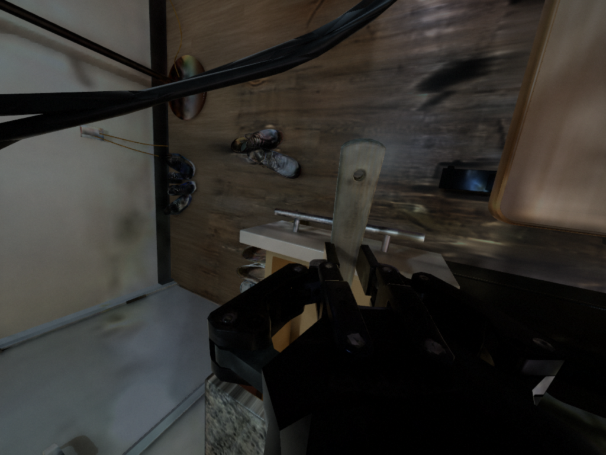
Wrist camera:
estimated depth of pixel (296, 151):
1137 millimetres
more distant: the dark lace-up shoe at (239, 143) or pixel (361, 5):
The dark lace-up shoe at (239, 143)
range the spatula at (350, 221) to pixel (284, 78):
1236 millimetres
